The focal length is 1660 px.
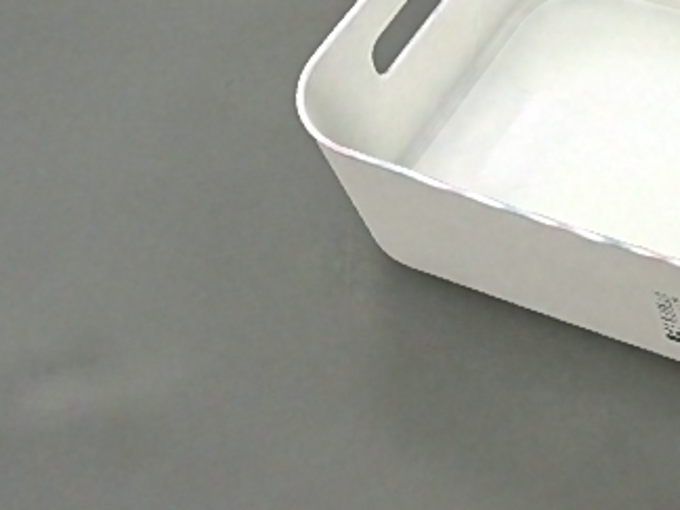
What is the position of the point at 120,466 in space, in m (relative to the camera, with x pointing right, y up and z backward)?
(-0.093, -0.091, -0.720)

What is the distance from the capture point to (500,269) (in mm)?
680

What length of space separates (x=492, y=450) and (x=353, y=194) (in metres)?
0.122

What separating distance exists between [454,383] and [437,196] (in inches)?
3.89

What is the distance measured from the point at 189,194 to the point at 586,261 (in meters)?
0.241

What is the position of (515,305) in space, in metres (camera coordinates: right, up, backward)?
(0.077, -0.022, -0.727)

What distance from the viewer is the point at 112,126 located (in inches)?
32.87

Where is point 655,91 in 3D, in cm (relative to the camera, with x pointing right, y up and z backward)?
(14.7, 7.6, -76.2)

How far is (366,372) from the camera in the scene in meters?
0.723

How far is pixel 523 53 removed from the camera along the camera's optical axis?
2.620 feet

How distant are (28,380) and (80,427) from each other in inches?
1.49

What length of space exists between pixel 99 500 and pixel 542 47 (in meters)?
0.298

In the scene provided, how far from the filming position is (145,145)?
0.823 m

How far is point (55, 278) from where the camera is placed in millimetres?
787

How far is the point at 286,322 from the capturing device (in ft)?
2.449

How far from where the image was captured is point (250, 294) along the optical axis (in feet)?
2.490

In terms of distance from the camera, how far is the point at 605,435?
26.83 inches
